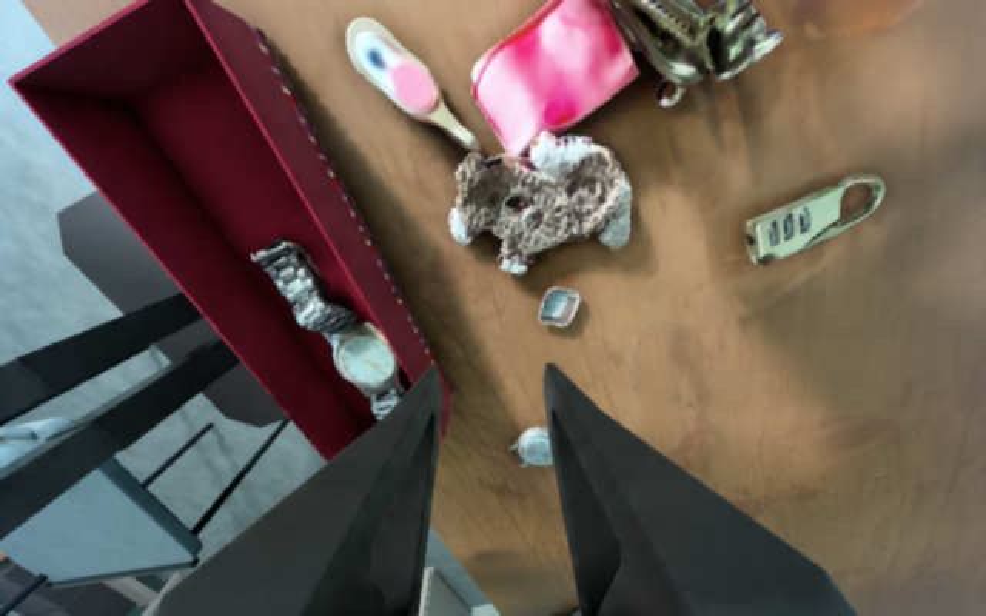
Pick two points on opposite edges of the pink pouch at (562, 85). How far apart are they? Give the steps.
Real size ≈ 3.8 cm
Endpoints: (520, 27), (586, 117)
Apparent size = sqrt((586 - 520)^2 + (117 - 27)^2) = 112 px
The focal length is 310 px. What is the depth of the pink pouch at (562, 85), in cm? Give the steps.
Depth = focal length * real size / apparent size = 310 * 3.8 / 112 = 10.5 cm
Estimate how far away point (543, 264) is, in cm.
15.0
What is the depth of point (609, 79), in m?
0.107
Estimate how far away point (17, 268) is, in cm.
92.0
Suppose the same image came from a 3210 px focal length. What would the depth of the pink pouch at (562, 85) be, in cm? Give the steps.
Depth = focal length * real size / apparent size = 3210 * 3.8 / 112 = 108.9 cm
